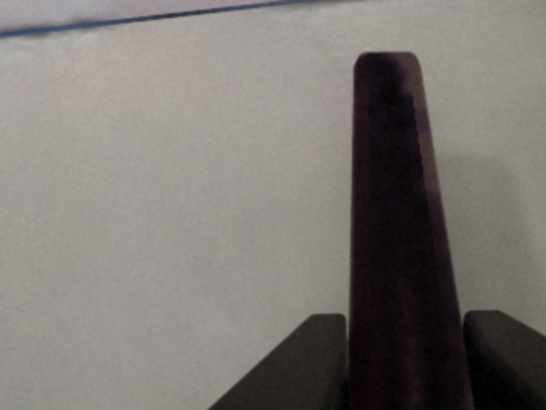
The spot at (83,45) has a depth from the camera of 7.6 inches.
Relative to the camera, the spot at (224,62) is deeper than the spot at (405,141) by 2.1 inches.
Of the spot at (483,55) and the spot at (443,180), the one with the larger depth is the spot at (483,55).
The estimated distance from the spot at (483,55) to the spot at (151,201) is 2.9 inches.
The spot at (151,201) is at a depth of 6.2 inches.
